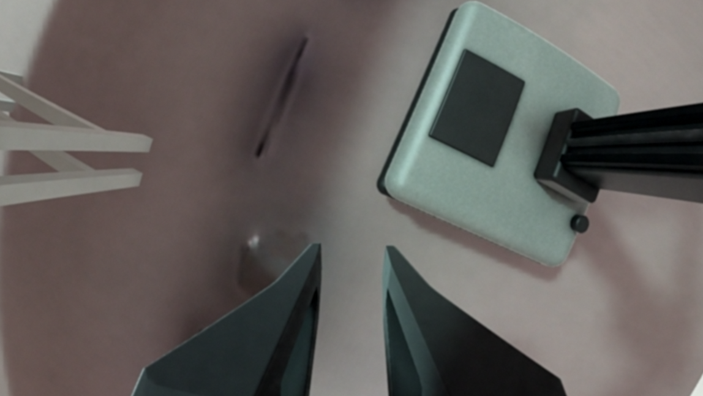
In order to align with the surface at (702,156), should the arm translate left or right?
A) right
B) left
A
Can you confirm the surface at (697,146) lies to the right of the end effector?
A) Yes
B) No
A
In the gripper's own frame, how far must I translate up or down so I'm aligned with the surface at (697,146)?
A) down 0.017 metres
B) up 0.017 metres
A
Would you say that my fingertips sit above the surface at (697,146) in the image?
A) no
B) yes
A
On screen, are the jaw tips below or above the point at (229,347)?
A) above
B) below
A
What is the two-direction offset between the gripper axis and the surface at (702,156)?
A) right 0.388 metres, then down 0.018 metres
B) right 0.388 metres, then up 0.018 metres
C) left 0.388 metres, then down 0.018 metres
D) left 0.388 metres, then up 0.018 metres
A
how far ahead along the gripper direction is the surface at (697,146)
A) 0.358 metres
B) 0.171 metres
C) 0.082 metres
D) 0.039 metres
B
